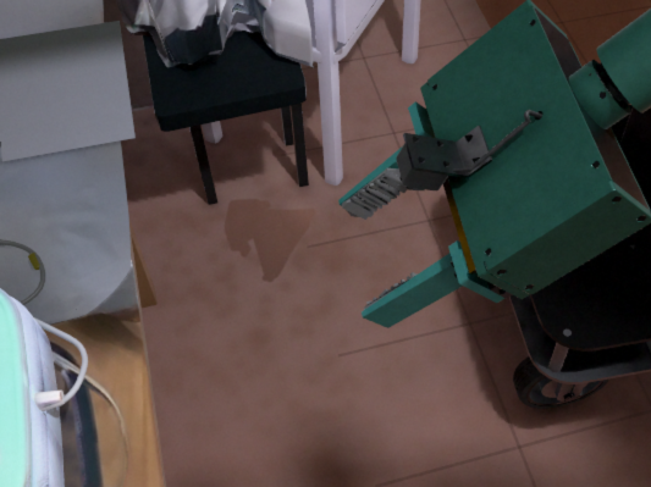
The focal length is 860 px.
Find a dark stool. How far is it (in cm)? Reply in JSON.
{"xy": [205, 93], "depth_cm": 148.3}
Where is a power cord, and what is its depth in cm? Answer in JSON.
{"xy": [69, 397], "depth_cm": 68.6}
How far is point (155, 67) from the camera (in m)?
1.519
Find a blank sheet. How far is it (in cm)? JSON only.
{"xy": [40, 112], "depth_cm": 98.7}
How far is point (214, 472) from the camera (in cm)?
151.6
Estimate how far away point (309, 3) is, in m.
1.698
